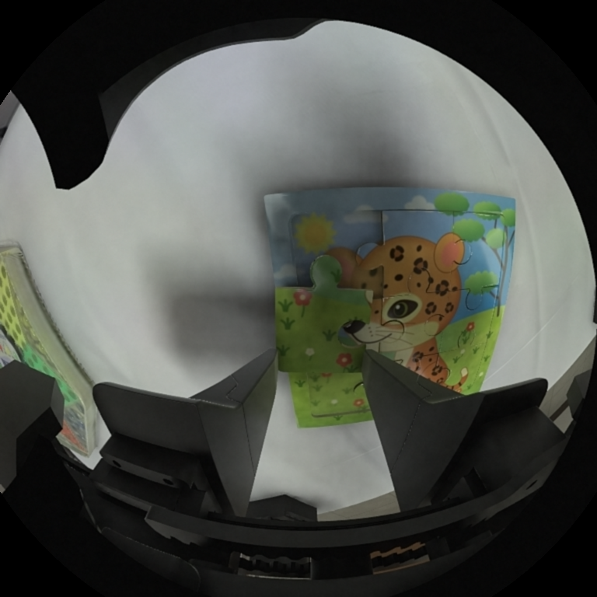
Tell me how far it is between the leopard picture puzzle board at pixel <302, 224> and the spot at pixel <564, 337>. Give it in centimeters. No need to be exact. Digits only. 28
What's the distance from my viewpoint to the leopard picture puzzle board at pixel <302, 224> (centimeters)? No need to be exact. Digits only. 11
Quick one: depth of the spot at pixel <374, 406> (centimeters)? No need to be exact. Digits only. 9
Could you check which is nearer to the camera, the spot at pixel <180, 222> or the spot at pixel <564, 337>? spot at pixel <180, 222>
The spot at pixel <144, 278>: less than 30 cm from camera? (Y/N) Y
